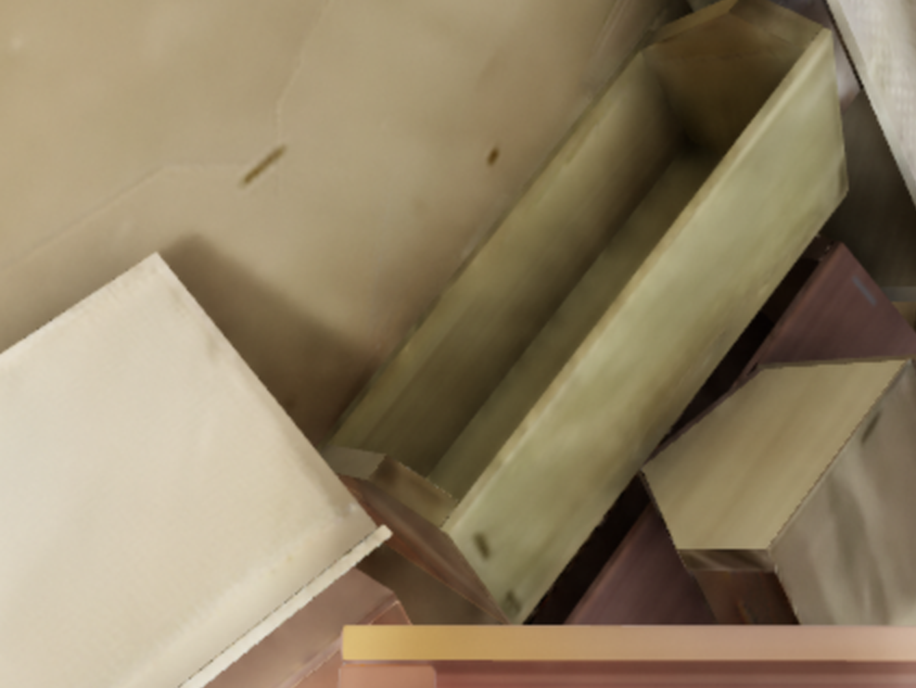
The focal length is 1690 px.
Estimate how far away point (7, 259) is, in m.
0.28
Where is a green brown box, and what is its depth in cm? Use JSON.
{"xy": [422, 448], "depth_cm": 36.3}
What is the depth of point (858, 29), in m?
0.32
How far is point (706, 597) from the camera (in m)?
0.38
